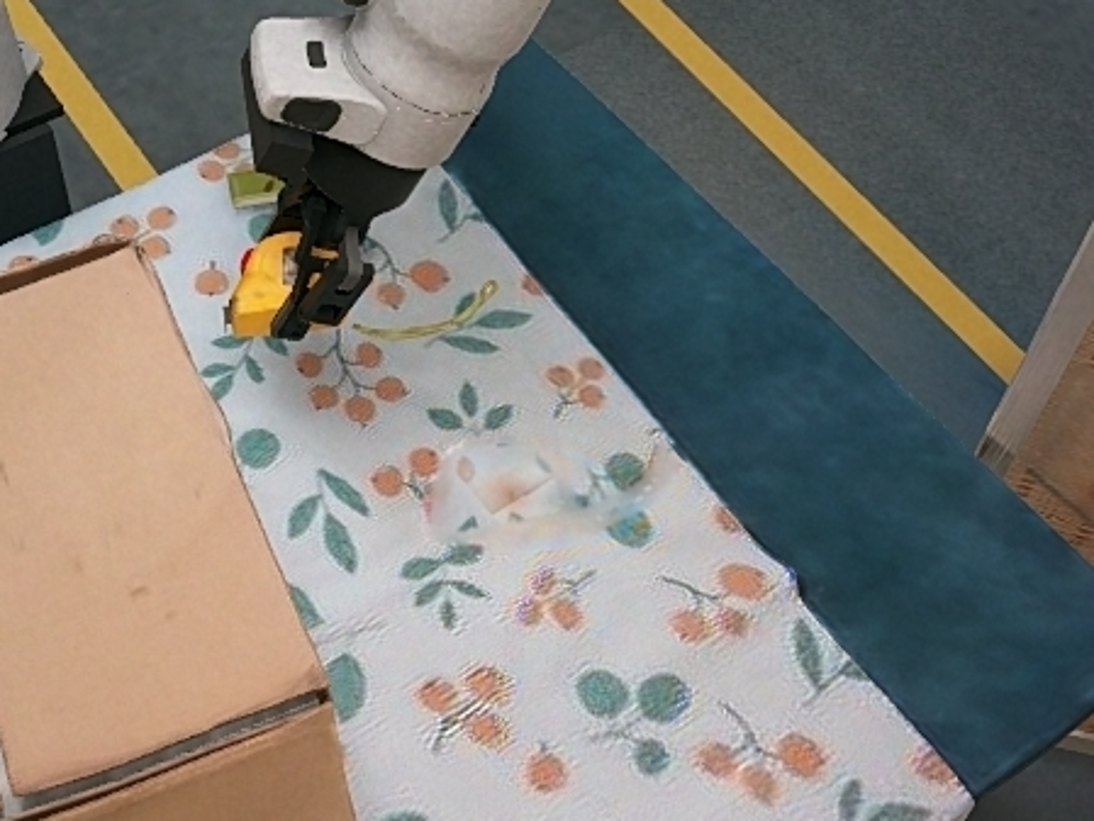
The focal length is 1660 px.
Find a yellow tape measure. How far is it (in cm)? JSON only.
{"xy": [276, 266], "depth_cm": 106.3}
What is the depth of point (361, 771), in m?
1.005
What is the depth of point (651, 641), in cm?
106.2
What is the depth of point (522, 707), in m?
1.033
